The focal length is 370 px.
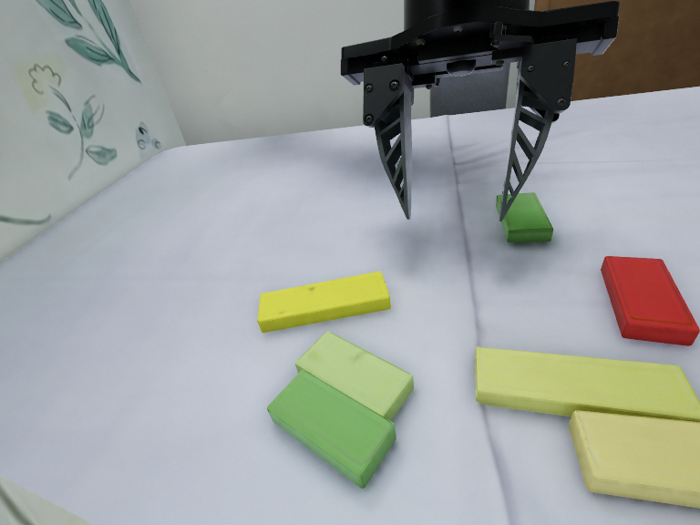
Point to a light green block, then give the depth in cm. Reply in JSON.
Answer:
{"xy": [361, 373], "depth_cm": 20.1}

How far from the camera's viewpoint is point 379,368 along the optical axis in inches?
7.97

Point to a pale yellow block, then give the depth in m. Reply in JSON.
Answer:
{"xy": [606, 439], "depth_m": 0.159}

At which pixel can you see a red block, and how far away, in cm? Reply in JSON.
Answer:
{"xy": [641, 313], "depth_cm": 21.0}

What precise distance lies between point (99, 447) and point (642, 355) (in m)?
0.297

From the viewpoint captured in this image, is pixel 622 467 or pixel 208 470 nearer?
pixel 622 467

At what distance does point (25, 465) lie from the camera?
7.67 inches

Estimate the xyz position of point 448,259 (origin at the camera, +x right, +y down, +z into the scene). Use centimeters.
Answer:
(7.5, -0.2, 29.1)

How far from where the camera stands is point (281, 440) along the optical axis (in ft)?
0.620

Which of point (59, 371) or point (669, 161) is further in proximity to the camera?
point (669, 161)

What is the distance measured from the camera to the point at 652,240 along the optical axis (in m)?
0.278

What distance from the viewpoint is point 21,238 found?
1.390 feet

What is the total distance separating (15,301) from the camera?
329mm

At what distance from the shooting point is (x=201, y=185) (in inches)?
19.59

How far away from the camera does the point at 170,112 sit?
0.696m

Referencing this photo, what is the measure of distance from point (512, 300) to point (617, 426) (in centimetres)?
9.6

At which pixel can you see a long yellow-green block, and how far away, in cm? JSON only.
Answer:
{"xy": [664, 391], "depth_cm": 17.4}

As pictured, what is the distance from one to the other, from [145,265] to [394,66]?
0.285 meters

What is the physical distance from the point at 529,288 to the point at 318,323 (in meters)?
0.143

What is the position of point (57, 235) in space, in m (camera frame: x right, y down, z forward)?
(-0.359, -0.033, 0.434)
